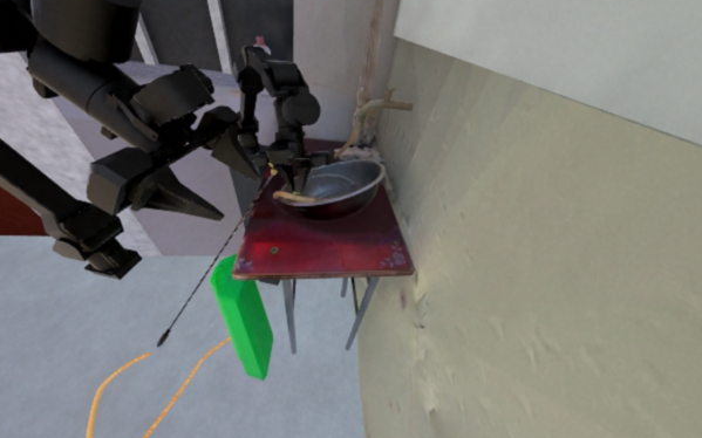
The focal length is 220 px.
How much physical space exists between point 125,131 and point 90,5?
0.099 meters

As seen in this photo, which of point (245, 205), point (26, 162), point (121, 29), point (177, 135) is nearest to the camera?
point (121, 29)

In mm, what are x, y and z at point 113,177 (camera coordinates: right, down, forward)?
(-203, -34, 164)

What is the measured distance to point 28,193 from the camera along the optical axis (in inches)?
12.12

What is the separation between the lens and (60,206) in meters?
0.339

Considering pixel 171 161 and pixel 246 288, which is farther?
pixel 246 288

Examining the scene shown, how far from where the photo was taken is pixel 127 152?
0.583 ft

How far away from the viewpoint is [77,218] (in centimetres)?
34.8

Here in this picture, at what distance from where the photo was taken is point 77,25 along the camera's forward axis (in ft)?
0.502

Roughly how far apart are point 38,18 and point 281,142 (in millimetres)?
319

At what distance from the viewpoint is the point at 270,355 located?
4.034 ft

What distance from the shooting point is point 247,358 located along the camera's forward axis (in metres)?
1.010

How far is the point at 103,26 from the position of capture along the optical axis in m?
0.160

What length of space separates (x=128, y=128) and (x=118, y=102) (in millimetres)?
24

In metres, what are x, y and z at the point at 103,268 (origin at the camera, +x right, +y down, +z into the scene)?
(-0.549, 0.105, 0.429)

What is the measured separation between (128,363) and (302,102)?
1.633 metres

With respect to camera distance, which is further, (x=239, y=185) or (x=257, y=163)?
(x=239, y=185)

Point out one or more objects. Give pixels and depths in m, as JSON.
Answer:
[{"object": "orange hose", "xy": [88, 430], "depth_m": 0.885}, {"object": "tall bright green container", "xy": [254, 336], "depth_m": 0.918}, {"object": "yellow tube", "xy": [274, 171], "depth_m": 0.637}]
